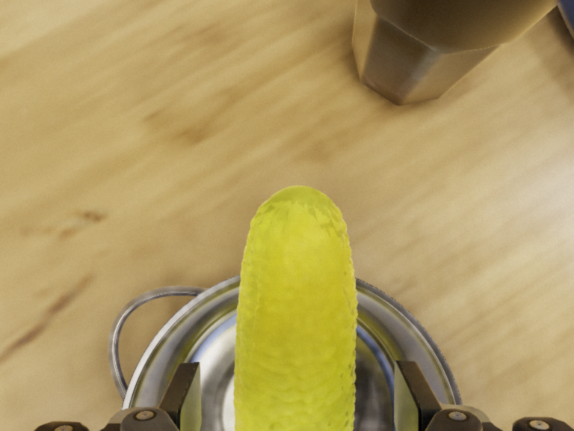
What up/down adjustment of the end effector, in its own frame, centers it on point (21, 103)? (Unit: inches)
up 3.9
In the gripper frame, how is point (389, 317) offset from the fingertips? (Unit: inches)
right 1.4, up 0.6, forward 1.2
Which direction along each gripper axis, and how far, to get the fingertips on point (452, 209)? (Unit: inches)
right 2.9, up 2.0, forward 3.2
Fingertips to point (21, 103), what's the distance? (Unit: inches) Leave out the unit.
7.3
